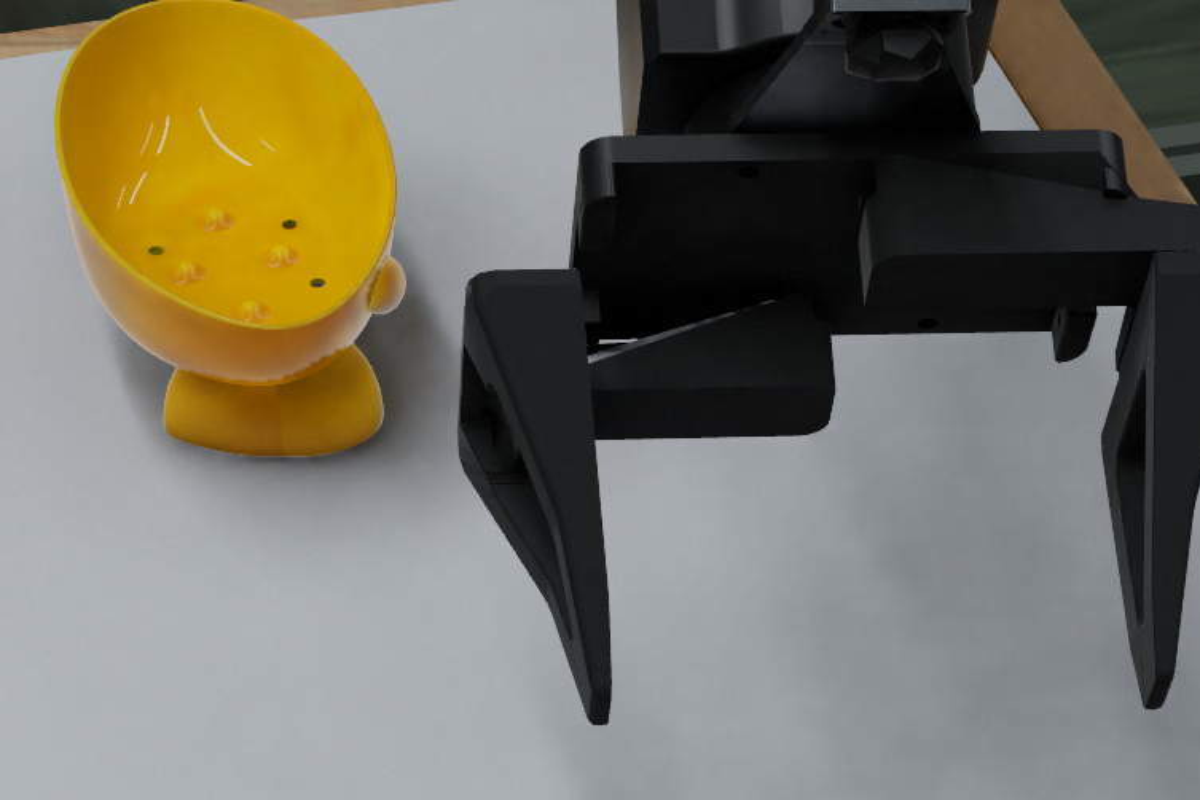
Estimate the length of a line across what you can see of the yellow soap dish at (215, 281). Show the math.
True size ≈ 7.1 cm
Opposite edges: (75, 242), (395, 214)
Size in the image = √((395 - 75)² + (242 - 214)²) = 321 px
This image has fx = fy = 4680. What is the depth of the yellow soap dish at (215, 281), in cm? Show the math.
Depth = focal length · true size / size in the image = 4680 · 7.1 / 321 = 103.5 cm
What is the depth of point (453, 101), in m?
1.162
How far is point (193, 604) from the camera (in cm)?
100.9
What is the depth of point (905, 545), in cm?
103.5
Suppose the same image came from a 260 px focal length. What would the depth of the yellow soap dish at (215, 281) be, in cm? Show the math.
Depth = focal length · true size / size in the image = 260 · 7.1 / 321 = 5.8 cm
